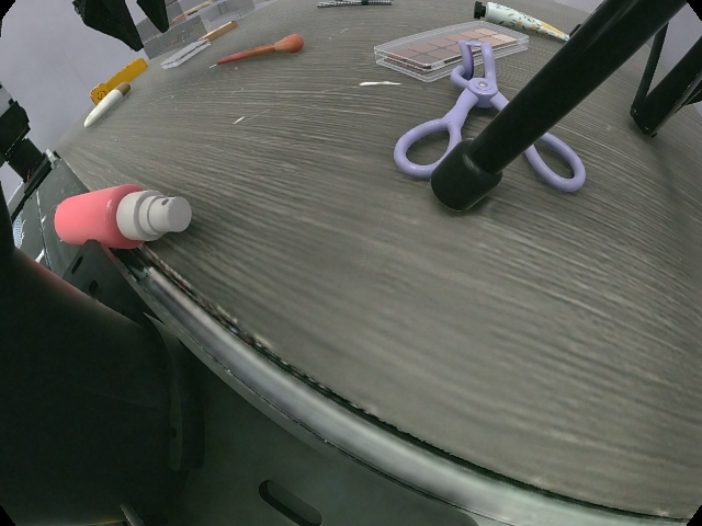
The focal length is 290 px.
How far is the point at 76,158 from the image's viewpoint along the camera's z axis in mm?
253

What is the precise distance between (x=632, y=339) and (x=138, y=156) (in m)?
0.305

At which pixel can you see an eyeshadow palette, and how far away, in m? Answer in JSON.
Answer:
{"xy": [407, 52], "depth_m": 0.149}

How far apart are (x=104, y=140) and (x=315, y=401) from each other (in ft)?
1.219

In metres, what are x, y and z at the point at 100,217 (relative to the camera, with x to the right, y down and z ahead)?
(-0.113, -0.021, 0.098)

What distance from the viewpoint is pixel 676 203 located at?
0.258 ft

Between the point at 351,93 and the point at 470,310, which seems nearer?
the point at 470,310

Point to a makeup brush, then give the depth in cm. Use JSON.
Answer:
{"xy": [293, 42], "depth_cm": 19.9}

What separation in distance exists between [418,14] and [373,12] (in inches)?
2.35

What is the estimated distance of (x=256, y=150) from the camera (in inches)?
5.48

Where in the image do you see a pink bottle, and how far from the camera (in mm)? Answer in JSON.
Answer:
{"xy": [88, 215], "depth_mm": 101}

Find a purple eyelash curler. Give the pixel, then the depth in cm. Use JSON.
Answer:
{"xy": [478, 92], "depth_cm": 11.2}

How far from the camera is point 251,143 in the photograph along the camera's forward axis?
5.67 inches

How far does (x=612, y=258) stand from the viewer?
0.077 metres

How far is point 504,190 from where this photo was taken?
99 mm

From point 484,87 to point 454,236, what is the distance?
82mm

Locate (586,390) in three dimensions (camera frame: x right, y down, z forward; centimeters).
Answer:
(6.8, 3.7, 6.0)

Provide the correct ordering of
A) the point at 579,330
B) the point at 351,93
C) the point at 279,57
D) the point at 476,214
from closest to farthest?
the point at 579,330 → the point at 476,214 → the point at 351,93 → the point at 279,57

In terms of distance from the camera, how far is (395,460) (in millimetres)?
64

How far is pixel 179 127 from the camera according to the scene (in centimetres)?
18.3

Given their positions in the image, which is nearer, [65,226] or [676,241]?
[676,241]
